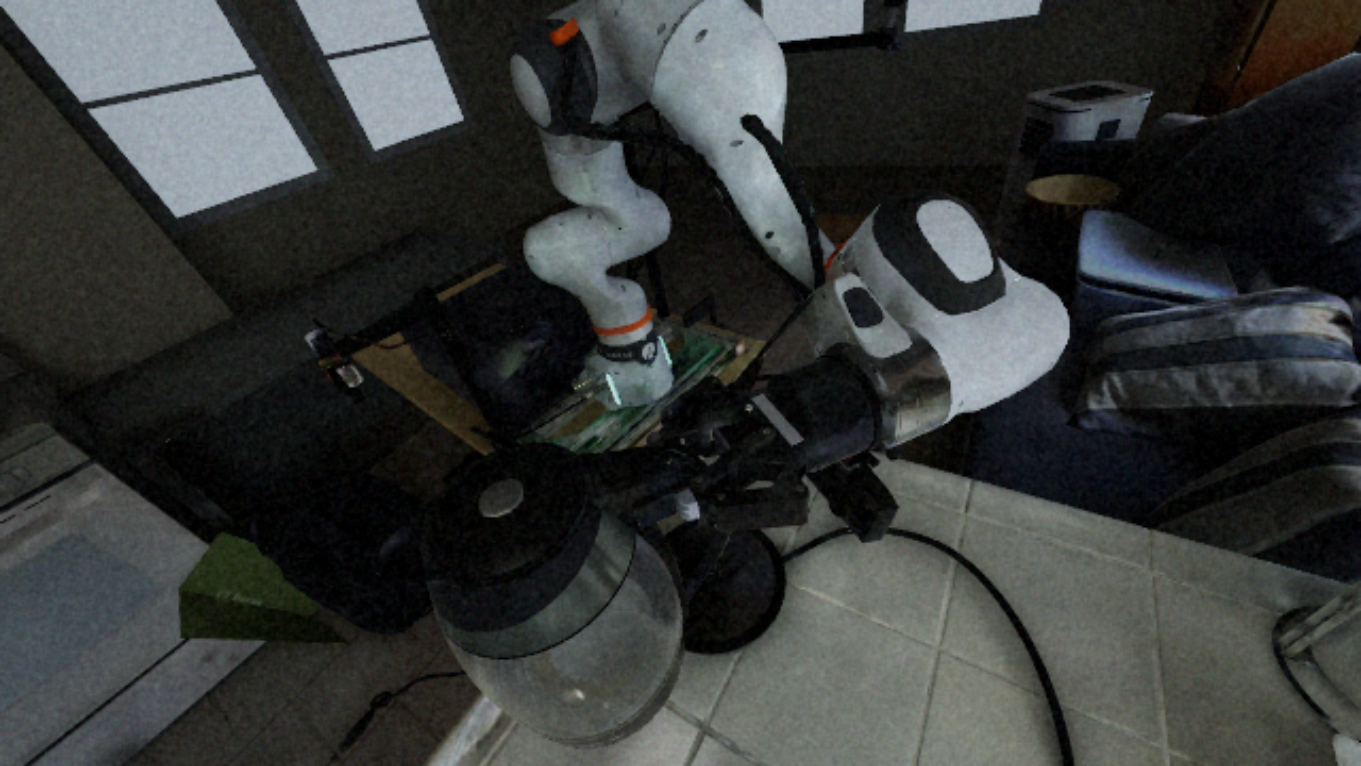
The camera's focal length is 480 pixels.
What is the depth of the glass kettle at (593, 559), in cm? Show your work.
Actual size ≈ 19.0 cm
Edge pixels: (468, 676), (702, 459)
Apparent size = √((702 − 468)² + (676 − 459)²) = 319 px
Distance = focal length × actual size ÷ apparent size = 480 × 19.0 ÷ 319 = 28.6 cm
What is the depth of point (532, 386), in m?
1.017
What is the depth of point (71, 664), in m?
1.222
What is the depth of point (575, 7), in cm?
47.4
